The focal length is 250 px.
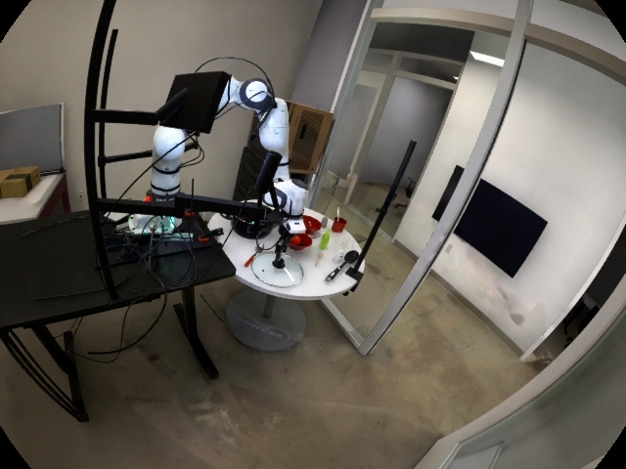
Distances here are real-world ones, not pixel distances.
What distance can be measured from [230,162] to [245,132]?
0.32 meters

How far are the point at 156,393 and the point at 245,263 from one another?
0.95 meters

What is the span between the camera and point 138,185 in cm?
180.3

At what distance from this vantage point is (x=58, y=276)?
1.702ft

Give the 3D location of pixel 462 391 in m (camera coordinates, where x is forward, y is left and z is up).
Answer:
(1.536, -1.222, -1.286)

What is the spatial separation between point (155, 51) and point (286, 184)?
163.3 centimetres

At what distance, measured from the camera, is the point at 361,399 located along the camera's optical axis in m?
1.38

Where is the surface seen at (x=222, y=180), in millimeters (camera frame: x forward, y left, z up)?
(2279, 867, 520)

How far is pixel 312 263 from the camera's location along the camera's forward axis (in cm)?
126.8

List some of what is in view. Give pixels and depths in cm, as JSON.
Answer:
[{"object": "glass lid", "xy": [273, 269], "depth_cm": 109.3}, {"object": "parcel", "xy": [32, 180], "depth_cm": 94.7}]

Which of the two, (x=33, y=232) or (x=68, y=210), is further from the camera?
(x=68, y=210)

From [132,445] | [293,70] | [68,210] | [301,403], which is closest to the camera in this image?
[132,445]

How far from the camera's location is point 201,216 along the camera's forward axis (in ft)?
3.54

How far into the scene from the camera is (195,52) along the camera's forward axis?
145.2 cm

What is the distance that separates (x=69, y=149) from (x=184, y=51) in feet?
3.93

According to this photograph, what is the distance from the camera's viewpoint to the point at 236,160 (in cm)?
224.4

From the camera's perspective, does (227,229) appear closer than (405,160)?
No

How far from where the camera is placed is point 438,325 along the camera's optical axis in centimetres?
219.1
